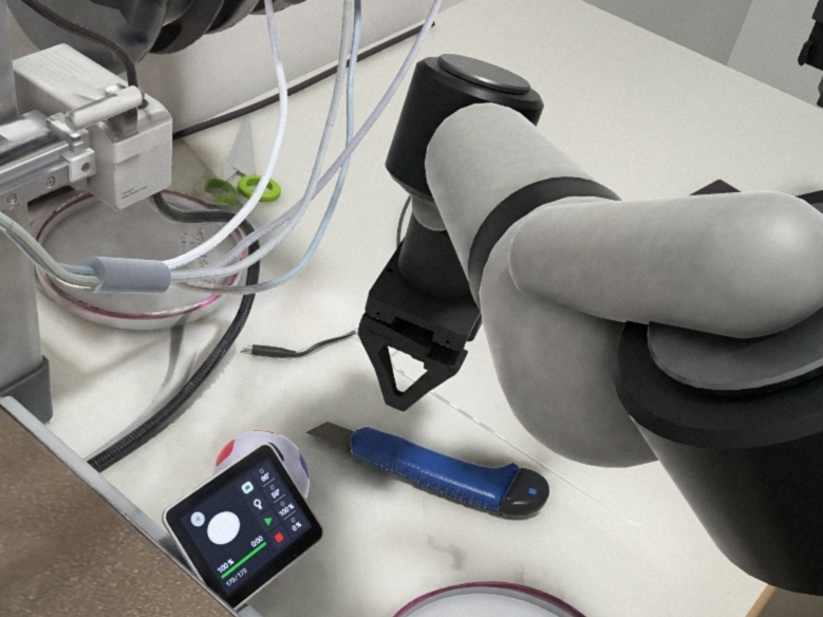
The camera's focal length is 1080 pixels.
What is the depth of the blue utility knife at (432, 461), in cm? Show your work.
Real size ~ 17.3 cm
Endpoints: (322, 423), (546, 502)
Size in the image = sqrt((546 - 322)**2 + (502 - 423)**2) = 238 px
Distance = focal length * real size / size in the image = 1080 * 17.3 / 238 = 78.5 cm
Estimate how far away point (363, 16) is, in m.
1.226
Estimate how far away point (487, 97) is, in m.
0.485
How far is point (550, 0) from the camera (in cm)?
141.1
